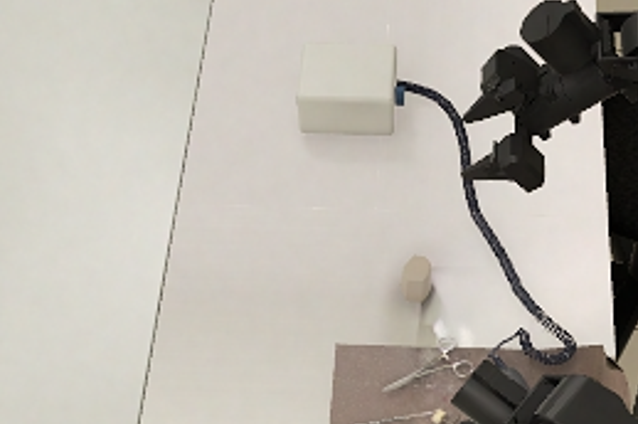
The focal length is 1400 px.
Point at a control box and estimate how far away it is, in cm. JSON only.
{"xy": [360, 82], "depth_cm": 200.7}
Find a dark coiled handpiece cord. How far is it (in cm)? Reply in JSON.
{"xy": [518, 289], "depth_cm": 186.9}
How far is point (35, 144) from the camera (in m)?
2.046
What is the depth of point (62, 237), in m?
1.945
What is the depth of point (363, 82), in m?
2.007
